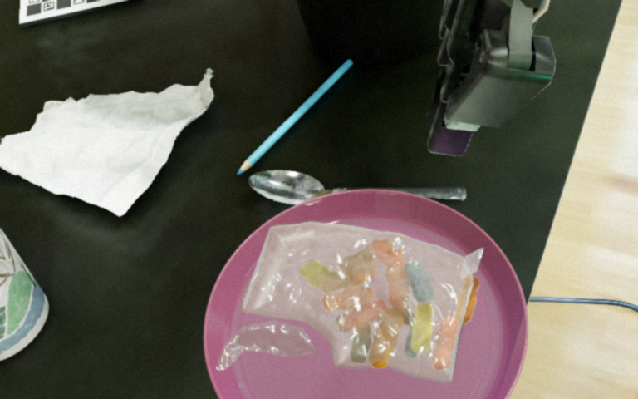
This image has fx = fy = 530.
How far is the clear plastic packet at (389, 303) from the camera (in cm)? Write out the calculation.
Actual span: about 13.3 cm
Edge pixels: (251, 280), (471, 317)
Span in the image = sqrt((471 - 251)^2 + (317 - 280)^2) = 223 px
Depth = focal length * actual span / span in the image = 530 * 13.3 / 223 = 31.6 cm
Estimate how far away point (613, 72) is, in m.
1.601
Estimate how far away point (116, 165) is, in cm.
45.5
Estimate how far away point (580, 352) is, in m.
1.036
